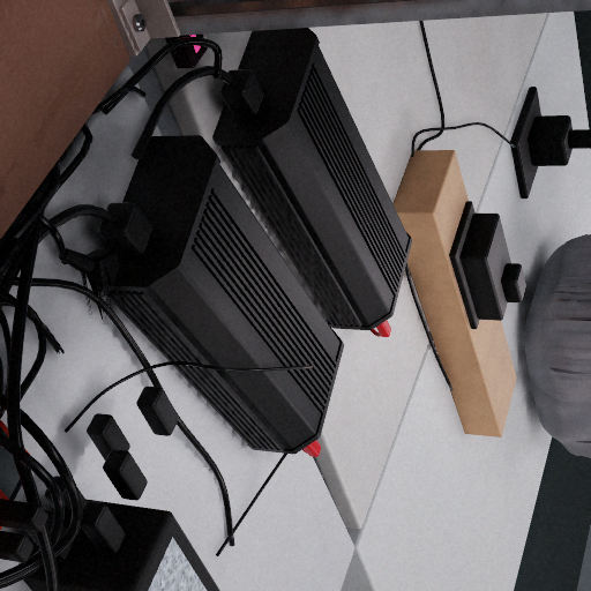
* **nearest to cam (the light brown block at (485, 352)|the desk cables at (103, 259)):** the desk cables
* **closest between pixel (453, 270) and pixel (371, 217):** pixel (371, 217)
* **distance from camera to pixel (24, 132):** 68 cm
* **pixel (494, 538) depth estimate:** 171 cm
* **distance camera to pixel (341, 6):** 72 cm
* **pixel (162, 275) depth (from camera):** 75 cm
* **camera-to-pixel (132, 311) distance:** 78 cm
* **measured distance pixel (341, 6) to the desk cables at (103, 259):** 22 cm
